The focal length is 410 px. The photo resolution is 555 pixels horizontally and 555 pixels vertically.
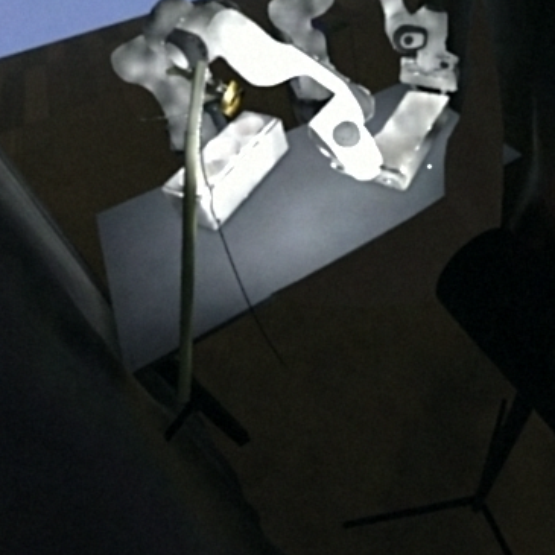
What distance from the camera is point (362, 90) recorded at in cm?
91.7

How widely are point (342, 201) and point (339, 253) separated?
188 millimetres

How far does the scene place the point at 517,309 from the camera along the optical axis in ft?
1.245

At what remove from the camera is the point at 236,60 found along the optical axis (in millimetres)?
913

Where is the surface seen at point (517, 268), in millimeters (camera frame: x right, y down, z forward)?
(243, -6, 394)

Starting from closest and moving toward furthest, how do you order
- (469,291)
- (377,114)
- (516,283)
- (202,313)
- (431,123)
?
(516,283), (469,291), (202,313), (431,123), (377,114)

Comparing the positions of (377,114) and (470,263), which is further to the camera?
(377,114)

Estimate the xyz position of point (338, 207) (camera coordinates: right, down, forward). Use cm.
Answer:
(17.0, -19.8, 116.8)

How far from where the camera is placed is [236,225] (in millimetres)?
1228

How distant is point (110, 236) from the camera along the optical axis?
4.374 ft

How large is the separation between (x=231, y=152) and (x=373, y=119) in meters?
0.505

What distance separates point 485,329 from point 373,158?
2.100 feet

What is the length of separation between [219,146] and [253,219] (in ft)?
0.886

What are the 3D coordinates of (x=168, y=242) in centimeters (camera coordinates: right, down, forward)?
(-30.4, -10.6, 125.7)

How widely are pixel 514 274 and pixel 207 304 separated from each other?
31.93 inches

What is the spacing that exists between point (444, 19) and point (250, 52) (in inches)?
25.38

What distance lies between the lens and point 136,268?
1.229m

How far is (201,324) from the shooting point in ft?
3.494

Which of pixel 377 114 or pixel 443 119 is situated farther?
pixel 377 114

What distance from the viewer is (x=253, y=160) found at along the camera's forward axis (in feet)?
4.115

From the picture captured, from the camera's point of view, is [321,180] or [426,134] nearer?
[426,134]

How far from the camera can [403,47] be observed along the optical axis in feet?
3.706

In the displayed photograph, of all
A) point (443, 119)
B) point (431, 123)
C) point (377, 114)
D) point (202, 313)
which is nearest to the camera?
point (202, 313)
